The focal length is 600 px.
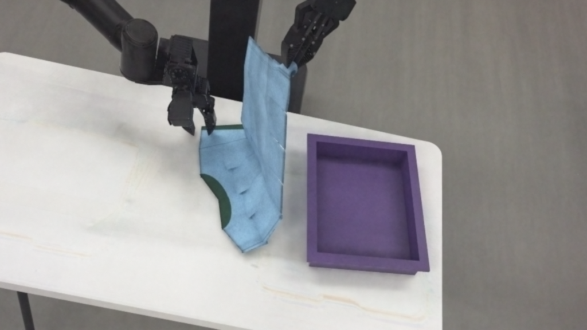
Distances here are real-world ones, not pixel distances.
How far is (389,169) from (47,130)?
844 millimetres

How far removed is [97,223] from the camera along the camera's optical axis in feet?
4.36

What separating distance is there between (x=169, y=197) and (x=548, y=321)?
5.100 feet

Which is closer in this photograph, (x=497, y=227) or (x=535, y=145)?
(x=497, y=227)

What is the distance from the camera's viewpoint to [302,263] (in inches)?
53.28

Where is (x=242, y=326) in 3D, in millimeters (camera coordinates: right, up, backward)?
(-106, -336, -1252)

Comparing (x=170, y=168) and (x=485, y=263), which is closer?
(x=170, y=168)

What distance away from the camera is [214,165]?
145.4 centimetres

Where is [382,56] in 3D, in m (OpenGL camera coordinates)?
(0.421, 0.517, -2.861)

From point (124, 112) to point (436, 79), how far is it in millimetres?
1737

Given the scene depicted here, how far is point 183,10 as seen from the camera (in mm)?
2824

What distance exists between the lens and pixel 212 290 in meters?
1.28

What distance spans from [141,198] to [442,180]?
1.48 m

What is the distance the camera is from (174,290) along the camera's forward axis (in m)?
1.27

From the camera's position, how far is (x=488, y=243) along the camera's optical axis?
2363mm

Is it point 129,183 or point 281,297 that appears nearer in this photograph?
point 281,297

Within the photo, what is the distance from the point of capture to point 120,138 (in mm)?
1463
